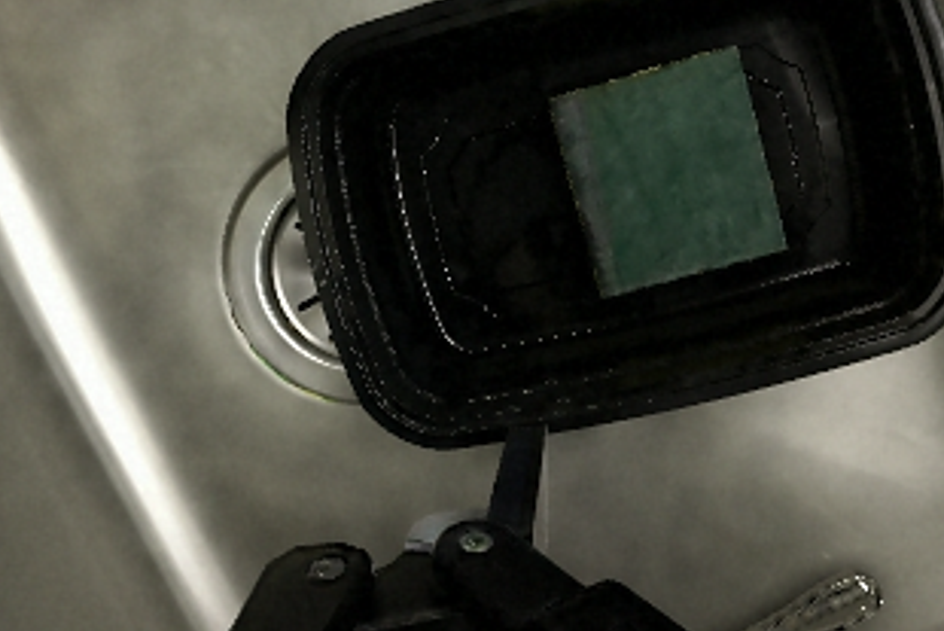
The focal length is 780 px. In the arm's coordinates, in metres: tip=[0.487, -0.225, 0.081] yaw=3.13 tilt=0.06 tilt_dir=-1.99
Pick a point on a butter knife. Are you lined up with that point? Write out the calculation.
Butter knife: pixel (863, 592)
Spot straight below the gripper: (667, 296)
Gap right in the image: about 0.080 m
Gap up in the image: about -0.120 m
Image right, in the arm's axes = (cos(yaw), sin(yaw)) = (cos(3.13), sin(3.13)) = (-1.000, 0.012)
Image up, in the arm's axes = (-sin(yaw), cos(yaw)) = (-0.012, -1.000)
Move = gap right * image right + gap up * image up = 0.080 * (-1.000, 0.012) + (-0.120) * (-0.012, -1.000) = (-0.079, 0.121) m
Target = tip + move = (0.487, -0.225) + (-0.079, 0.121) = (0.408, -0.104) m
Length of the move = sqrt((-0.079)^2 + 0.121^2) = 0.145 m
Lined up (within 0.02 m)? 0.145 >= 0.02, so no
